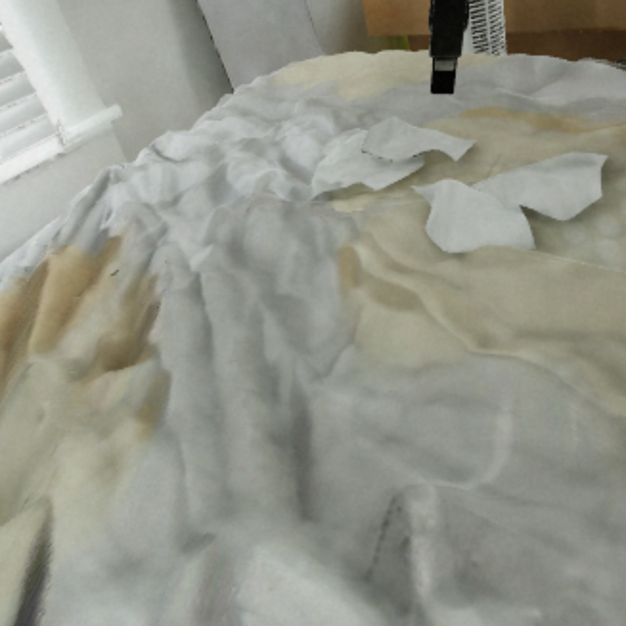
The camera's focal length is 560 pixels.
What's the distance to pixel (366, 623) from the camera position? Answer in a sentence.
That's 0.30 m.

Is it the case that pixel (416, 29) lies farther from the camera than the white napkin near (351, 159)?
yes

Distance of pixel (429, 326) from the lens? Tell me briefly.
Approximately 0.42 m.

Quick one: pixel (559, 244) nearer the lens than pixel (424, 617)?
no

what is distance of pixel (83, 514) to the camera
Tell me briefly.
0.37 m, roughly.

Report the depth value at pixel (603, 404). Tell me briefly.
Maybe 0.35 m.

